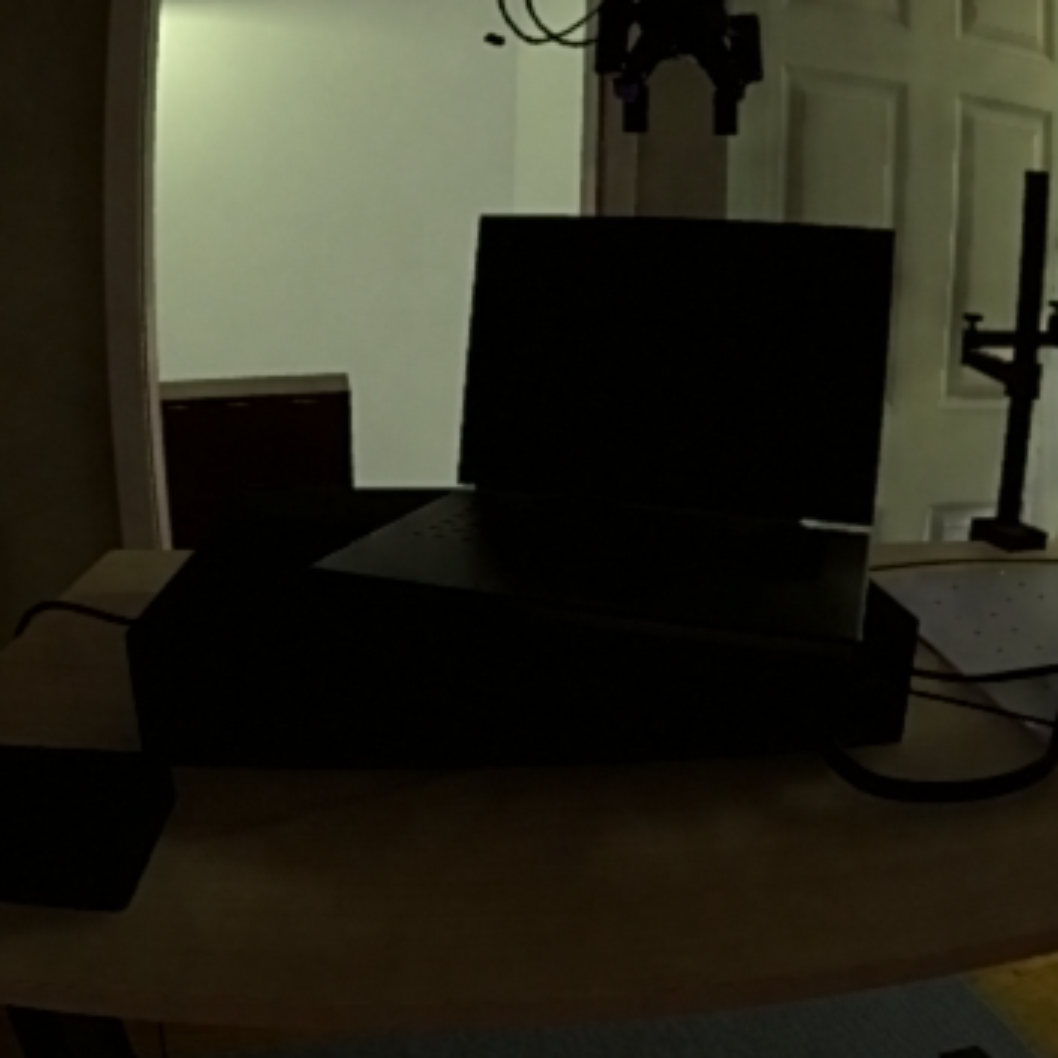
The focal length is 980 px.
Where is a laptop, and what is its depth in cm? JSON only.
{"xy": [701, 326], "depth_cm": 74.5}
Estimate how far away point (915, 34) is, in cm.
157.0
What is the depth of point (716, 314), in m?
0.741
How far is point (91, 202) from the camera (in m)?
1.377
